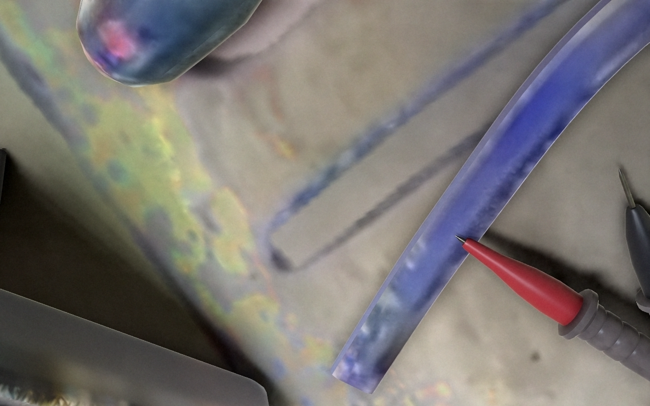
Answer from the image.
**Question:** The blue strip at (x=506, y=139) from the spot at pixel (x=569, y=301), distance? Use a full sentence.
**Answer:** As the crow flies, the blue strip at (x=506, y=139) to the spot at pixel (x=569, y=301) is 4.5 cm.

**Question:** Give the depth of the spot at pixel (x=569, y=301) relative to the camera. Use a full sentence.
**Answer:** The spot at pixel (x=569, y=301) has a depth from the camera of 18.3 cm.

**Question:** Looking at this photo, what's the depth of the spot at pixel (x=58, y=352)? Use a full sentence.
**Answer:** The depth of the spot at pixel (x=58, y=352) is 16.6 cm.

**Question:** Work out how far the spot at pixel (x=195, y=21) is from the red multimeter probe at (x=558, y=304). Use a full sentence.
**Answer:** In the real scene, the spot at pixel (x=195, y=21) and the red multimeter probe at (x=558, y=304) are separated by 11.2 cm, point to point.

